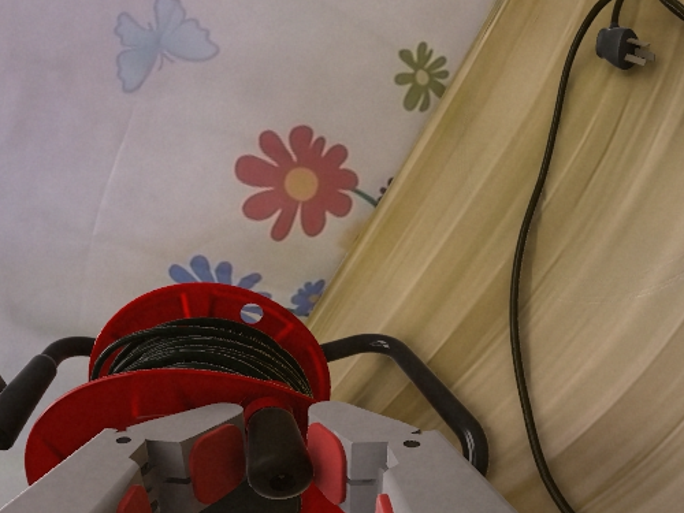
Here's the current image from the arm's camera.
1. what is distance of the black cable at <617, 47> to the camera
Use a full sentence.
The distance from the camera to the black cable at <617, 47> is 6.9 inches.
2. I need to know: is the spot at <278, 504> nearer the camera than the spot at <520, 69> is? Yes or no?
Yes.
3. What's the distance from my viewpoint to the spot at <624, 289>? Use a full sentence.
In this image, the depth of the spot at <624, 289> is roughly 6.7 inches.
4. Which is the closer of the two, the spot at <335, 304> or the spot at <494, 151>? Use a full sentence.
In the comparison between the spot at <335, 304> and the spot at <494, 151>, the closer to the camera is the spot at <494, 151>.
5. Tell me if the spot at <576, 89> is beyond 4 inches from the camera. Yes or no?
Yes.
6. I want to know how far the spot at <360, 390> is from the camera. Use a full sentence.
The distance from the camera to the spot at <360, 390> comes out to 14.8 inches.
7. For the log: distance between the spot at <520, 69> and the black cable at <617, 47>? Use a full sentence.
The actual distance between the spot at <520, 69> and the black cable at <617, 47> is close to 5.4 inches.
